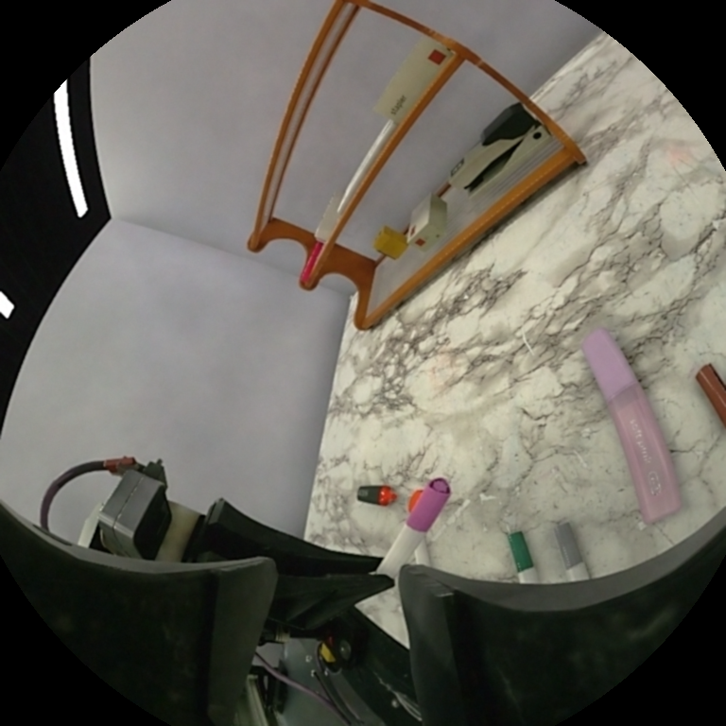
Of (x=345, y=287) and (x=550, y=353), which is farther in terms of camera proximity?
(x=345, y=287)

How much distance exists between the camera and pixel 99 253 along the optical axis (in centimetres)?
57.5

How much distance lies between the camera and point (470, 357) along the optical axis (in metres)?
0.281

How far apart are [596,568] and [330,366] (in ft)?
2.409

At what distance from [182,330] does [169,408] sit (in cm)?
21.1

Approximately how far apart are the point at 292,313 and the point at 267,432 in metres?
0.345

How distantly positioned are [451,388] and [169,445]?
0.625 m

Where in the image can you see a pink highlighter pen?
(654, 450)

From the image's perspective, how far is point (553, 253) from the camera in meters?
0.205

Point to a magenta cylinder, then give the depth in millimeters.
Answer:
(415, 521), 124 millimeters

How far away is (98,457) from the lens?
441 mm

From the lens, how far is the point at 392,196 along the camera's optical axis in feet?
1.793

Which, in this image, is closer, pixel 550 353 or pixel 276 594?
pixel 276 594

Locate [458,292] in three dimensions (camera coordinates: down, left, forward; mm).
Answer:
(-89, -121, 335)

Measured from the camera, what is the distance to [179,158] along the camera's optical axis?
46.0cm

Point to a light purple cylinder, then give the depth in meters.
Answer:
[612, 376], 0.121 meters

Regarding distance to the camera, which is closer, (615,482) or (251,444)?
(615,482)

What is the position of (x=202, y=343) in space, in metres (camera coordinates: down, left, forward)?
(-0.050, 0.417, 0.655)

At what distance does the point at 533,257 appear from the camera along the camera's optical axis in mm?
228

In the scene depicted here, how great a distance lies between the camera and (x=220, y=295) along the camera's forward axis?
28.26 inches
